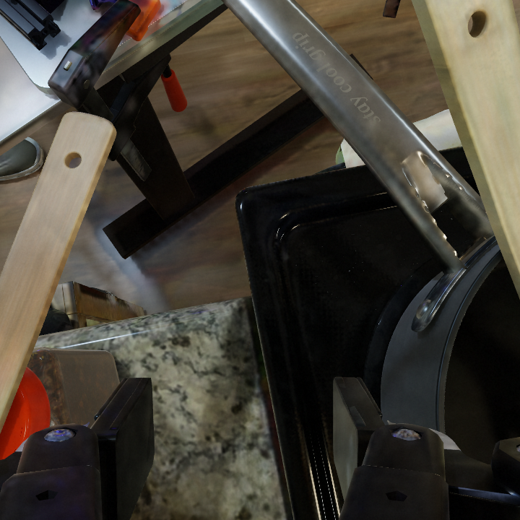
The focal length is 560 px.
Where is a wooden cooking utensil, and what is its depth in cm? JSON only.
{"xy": [27, 314], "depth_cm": 23.8}
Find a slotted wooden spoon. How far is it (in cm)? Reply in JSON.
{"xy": [502, 133], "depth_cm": 18.0}
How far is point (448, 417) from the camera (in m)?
0.308
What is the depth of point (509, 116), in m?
0.179
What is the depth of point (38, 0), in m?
0.461
